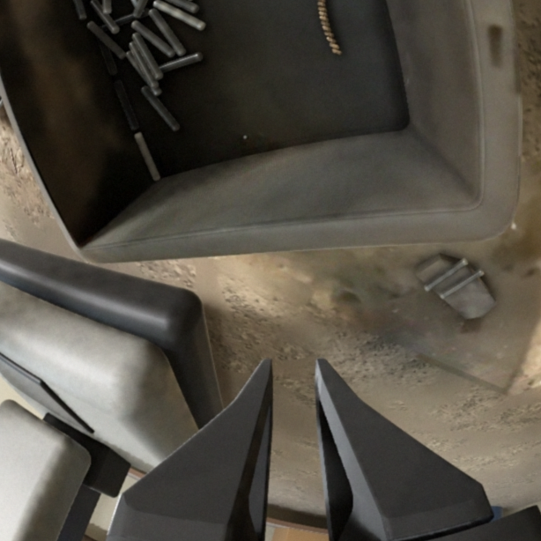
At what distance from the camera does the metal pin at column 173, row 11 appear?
About 19 cm from the camera.
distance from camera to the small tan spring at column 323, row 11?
17 cm, roughly.
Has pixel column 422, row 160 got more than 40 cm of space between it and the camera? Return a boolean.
False
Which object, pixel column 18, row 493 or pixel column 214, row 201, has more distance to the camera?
It would be pixel column 18, row 493.
